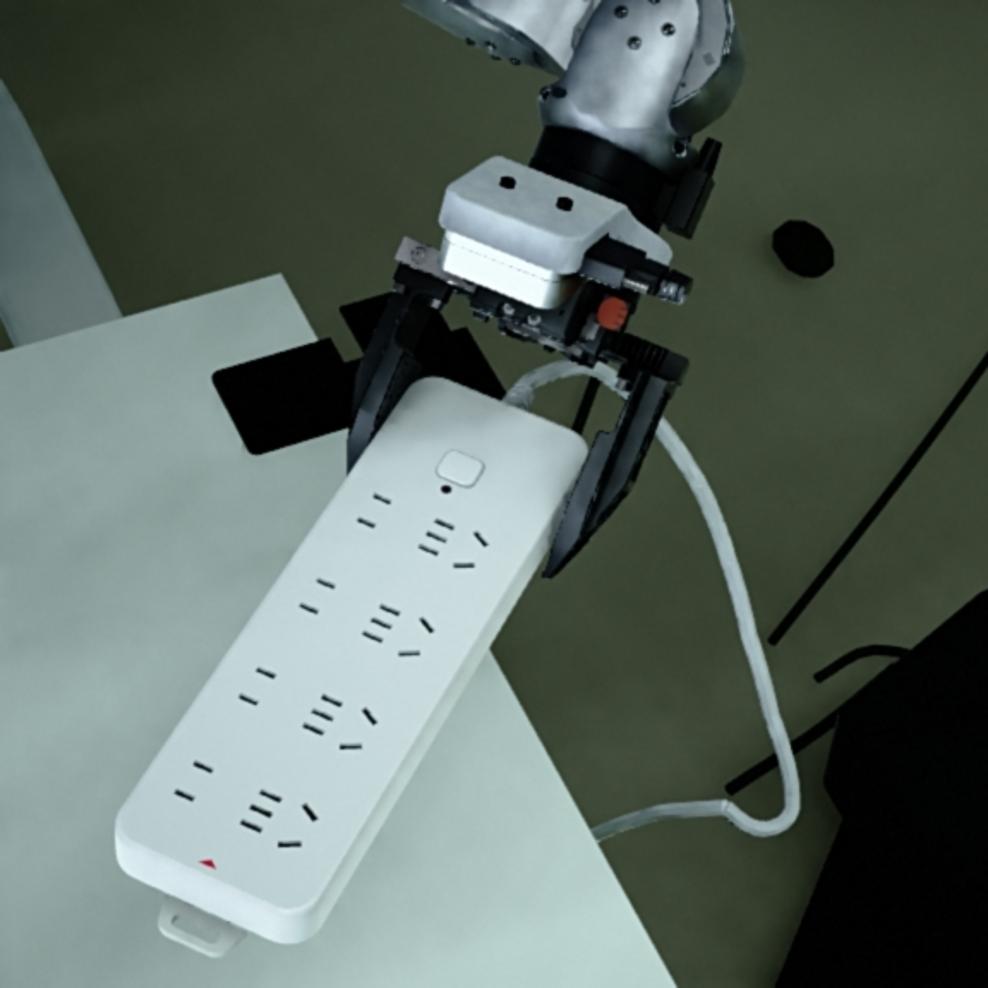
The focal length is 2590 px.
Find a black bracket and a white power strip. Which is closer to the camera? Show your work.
Black bracket: at (278, 386), depth ~ 104.2 cm
White power strip: at (361, 669), depth ~ 82.2 cm
Comparison: 82.2 < 104.2
Answer: white power strip
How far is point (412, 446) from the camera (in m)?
0.881
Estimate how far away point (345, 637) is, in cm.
82.9
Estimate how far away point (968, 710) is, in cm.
166.7
